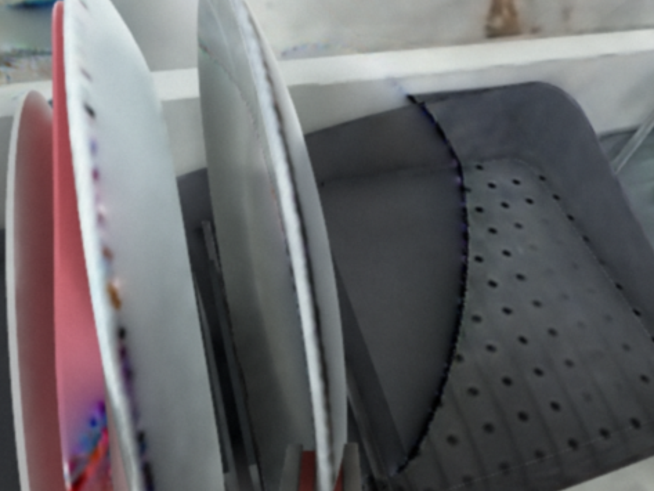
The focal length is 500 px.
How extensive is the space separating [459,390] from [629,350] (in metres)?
0.10

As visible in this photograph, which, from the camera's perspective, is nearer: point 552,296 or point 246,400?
point 246,400

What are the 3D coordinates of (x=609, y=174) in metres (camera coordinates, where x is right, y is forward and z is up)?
(0.171, 0.298, 0.042)

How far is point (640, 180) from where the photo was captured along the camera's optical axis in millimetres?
375

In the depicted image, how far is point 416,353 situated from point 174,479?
18.3 cm

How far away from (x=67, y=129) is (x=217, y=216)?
6.84 inches

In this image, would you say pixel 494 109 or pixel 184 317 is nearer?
pixel 184 317

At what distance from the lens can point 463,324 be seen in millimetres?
269

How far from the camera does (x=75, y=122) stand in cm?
8.5

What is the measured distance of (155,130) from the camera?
116 mm

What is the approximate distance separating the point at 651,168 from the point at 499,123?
14.9 cm

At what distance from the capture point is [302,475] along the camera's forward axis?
10.8 cm

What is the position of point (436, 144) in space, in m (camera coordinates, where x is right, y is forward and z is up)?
(0.072, 0.330, 0.066)

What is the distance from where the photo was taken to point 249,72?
17.4 centimetres

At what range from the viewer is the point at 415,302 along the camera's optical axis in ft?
0.90

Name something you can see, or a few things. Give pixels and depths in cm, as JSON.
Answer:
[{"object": "white plate", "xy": [174, 407], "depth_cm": 9.2}]

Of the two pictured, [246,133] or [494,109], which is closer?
[246,133]

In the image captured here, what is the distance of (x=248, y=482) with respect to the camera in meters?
0.23
